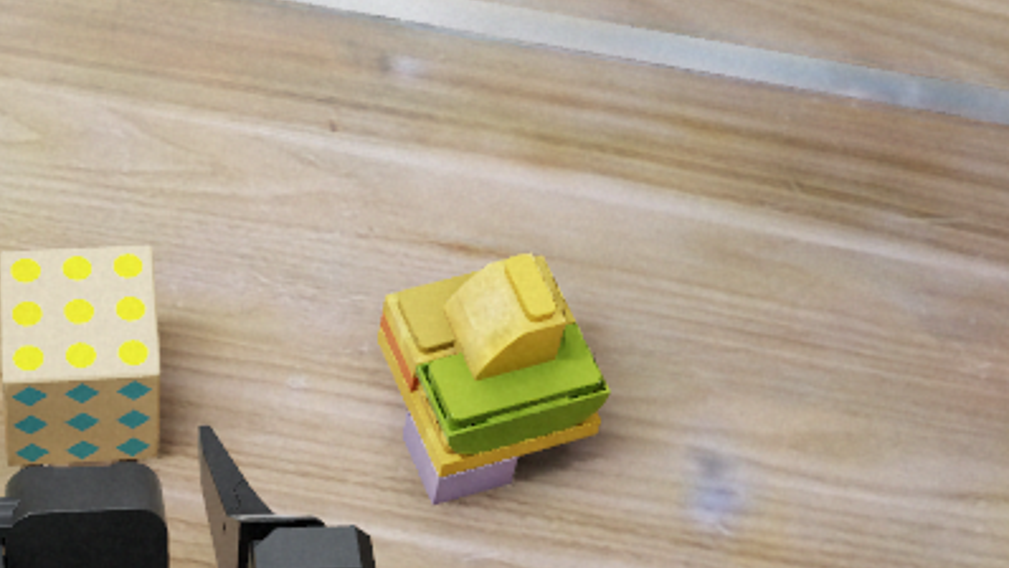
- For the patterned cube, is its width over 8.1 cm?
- No
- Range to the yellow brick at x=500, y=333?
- 91.9 cm
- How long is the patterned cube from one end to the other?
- 7.9 cm
